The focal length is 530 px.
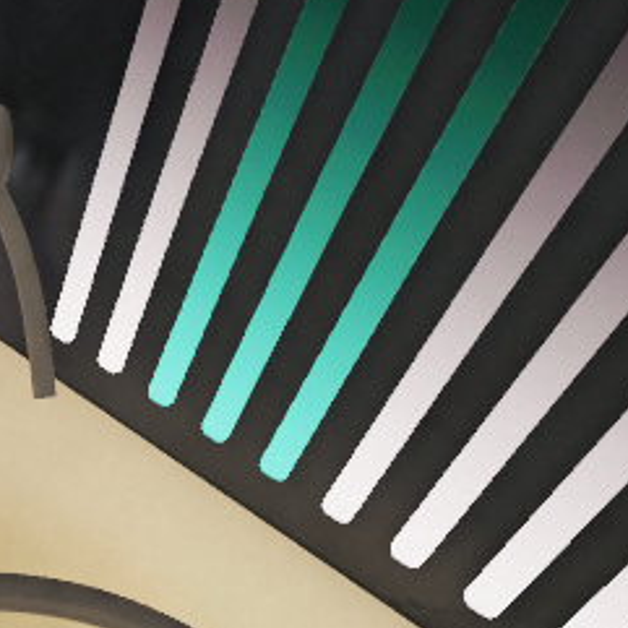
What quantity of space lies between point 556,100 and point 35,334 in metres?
0.124

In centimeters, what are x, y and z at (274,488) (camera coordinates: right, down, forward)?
(-1.2, 4.8, 14.1)

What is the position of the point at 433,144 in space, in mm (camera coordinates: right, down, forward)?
(21, -33, 123)

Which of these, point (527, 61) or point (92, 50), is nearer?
point (527, 61)

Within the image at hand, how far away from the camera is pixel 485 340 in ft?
0.410

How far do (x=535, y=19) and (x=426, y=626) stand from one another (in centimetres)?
13.2

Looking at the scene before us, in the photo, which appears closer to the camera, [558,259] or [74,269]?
[558,259]

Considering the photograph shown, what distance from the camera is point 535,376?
12.1cm

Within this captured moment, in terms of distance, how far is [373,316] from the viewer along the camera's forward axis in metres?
0.127

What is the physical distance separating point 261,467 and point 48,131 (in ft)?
0.365

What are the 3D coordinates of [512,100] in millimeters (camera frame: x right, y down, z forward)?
(34, -39, 119)

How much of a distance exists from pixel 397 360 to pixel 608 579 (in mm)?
63

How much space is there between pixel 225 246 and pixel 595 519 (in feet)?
0.328

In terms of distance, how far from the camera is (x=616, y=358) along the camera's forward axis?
4.74 inches

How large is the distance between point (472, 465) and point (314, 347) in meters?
0.043

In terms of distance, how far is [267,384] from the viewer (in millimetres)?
138

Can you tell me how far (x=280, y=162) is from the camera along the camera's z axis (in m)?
0.130

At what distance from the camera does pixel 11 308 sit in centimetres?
15.5

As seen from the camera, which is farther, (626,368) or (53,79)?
(53,79)

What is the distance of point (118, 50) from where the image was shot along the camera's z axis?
0.444 ft

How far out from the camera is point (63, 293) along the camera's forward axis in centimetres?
14.6
